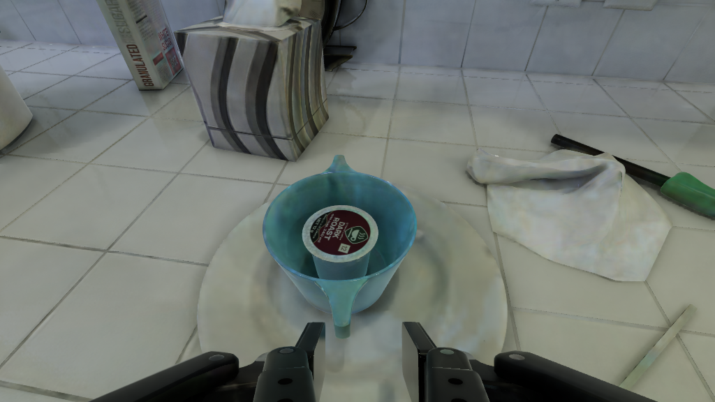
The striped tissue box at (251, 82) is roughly 15.0 cm across.
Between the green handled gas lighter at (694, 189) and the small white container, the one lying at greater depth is the green handled gas lighter.
